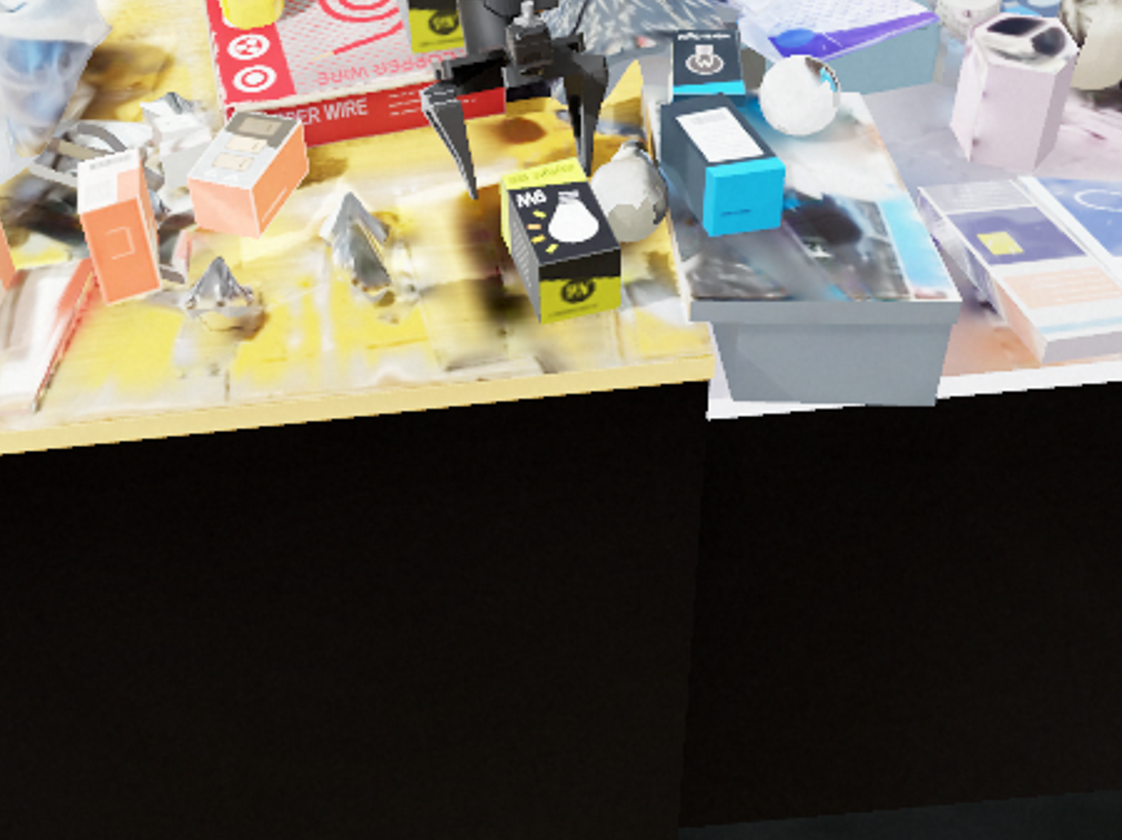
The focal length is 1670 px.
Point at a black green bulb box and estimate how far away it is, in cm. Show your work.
Pixel: (537, 228)
Endpoints: (543, 165), (580, 316)
Size in pixels = √((580 - 543)² + (316 - 165)²) = 155 px
True size ≈ 11.6 cm
Depth = focal length × true size / size in pixels = 1670 × 11.6 / 155 = 125.0 cm
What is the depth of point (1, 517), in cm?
124.2
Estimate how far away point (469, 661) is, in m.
1.407
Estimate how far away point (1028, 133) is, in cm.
134.5
